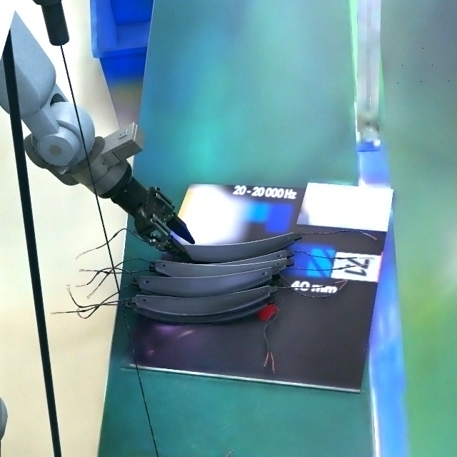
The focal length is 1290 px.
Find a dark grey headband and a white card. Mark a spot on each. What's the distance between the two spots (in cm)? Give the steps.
Dark grey headband: pixel (254, 280), depth ≈ 209.0 cm
White card: pixel (325, 210), depth ≈ 226.7 cm
Difference across the image ≈ 17.2 cm
Depth difference = 226.7 - 209.0 = 17.7 cm
Total distance = √(difference across the image² + depth difference²) = √(17.2² + 17.7²) = 24.7 cm
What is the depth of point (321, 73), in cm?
257.8
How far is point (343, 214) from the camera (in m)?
2.25
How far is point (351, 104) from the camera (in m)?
2.50
